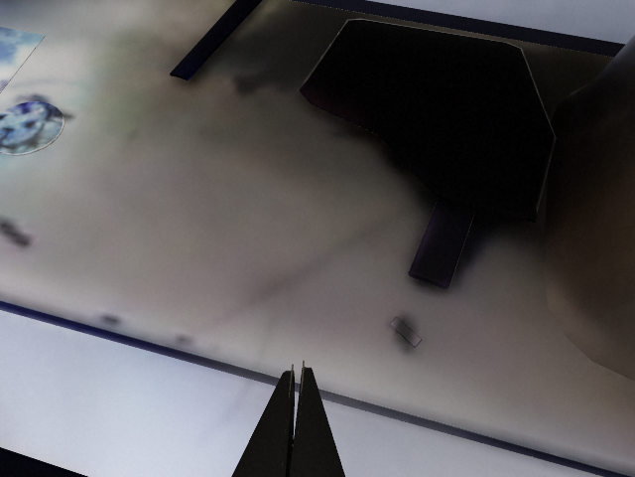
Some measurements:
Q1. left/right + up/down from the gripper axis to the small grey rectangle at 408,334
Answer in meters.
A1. Move 0.033 m to the right and 0.039 m down.

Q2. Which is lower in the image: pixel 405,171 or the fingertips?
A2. In the image, the fingertips appear lower than pixel 405,171.

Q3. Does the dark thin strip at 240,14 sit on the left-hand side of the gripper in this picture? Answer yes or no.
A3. yes

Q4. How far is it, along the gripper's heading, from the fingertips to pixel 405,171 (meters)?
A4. 0.112 m.

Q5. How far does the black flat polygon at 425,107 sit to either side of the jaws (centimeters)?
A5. Roughly 4.7 cm to the right.

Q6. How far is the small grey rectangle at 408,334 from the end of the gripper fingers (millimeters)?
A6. About 77 mm straight-line.

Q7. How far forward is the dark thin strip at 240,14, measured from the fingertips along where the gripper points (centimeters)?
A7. Still 18.1 cm.

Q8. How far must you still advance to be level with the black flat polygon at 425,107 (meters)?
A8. I'd say 0.129 m.

